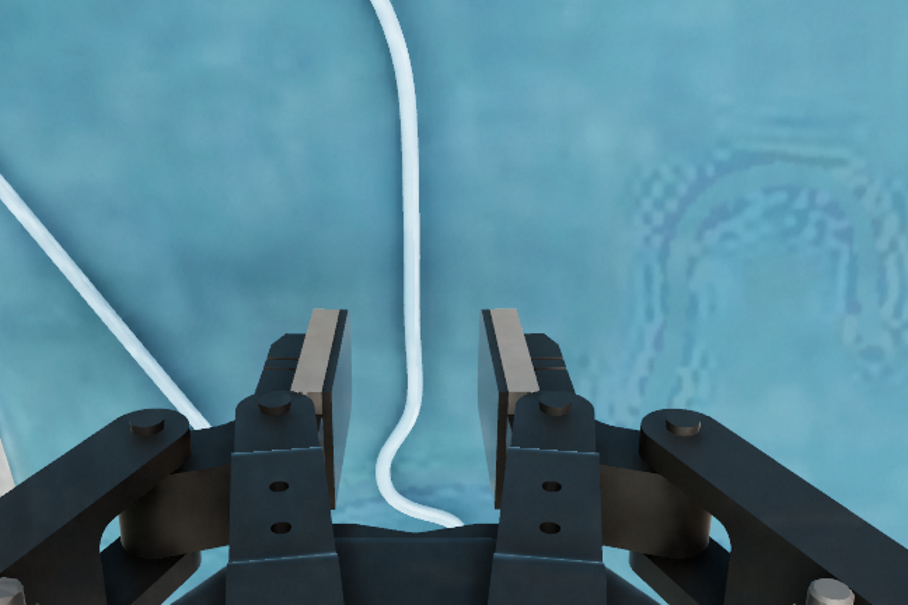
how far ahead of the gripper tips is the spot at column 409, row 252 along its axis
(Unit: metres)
about 0.062 m
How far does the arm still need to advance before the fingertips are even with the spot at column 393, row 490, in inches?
about 2.5 in
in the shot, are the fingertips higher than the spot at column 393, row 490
yes
